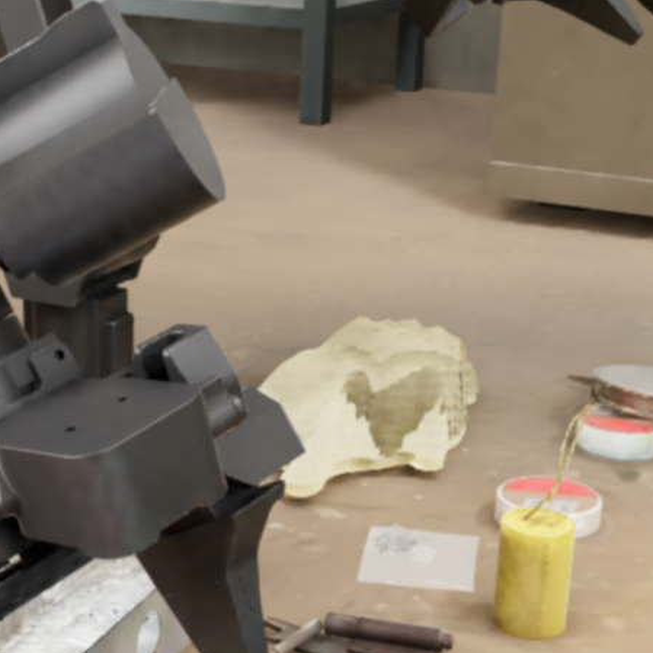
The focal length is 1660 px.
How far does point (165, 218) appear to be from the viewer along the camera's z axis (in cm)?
47.6

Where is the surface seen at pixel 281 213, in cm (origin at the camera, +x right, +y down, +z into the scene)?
(-4.6, -11.3, 168.6)

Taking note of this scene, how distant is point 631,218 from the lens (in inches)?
67.91

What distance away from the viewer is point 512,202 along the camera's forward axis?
1.777 meters

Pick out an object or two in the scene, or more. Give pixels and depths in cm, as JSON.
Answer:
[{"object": "yellow capacitor", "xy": [535, 551], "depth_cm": 78.7}, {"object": "pale yellow cloth", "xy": [371, 381], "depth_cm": 105.3}]

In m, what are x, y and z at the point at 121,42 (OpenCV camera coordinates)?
(-0.057, -0.078, 0.467)

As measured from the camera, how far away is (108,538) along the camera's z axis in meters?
0.437

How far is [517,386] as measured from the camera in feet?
3.873

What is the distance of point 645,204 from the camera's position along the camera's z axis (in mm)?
1615

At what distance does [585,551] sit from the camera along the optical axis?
0.906 metres

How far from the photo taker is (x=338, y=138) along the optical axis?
6.907 feet
